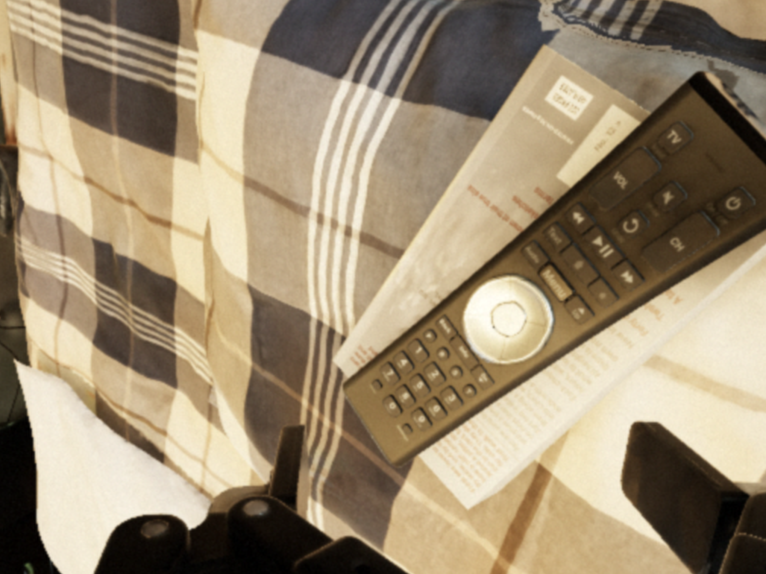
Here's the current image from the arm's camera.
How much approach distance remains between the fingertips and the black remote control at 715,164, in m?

About 0.031 metres.

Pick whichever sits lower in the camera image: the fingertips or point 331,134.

In the camera image, the fingertips appear lower than point 331,134.

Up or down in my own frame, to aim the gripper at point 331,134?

The gripper should go up.

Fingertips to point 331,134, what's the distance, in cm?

That's about 21.0 centimetres.

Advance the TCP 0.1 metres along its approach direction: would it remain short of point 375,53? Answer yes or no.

yes

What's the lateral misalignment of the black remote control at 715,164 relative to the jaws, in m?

Looks like 0.078 metres to the right.

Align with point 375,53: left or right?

That's left.

